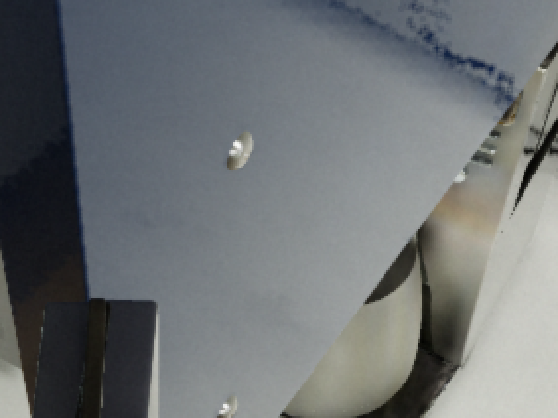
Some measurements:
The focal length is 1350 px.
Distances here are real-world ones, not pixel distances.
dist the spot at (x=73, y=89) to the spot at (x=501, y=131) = 26.4 inches
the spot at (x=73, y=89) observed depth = 7.8 inches
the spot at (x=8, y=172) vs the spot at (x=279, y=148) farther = The spot at (x=279, y=148)
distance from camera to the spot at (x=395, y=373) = 40.4 inches
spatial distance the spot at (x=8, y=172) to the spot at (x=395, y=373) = 32.5 inches
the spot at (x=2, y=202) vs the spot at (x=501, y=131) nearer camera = The spot at (x=2, y=202)
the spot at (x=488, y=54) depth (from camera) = 16.6 inches
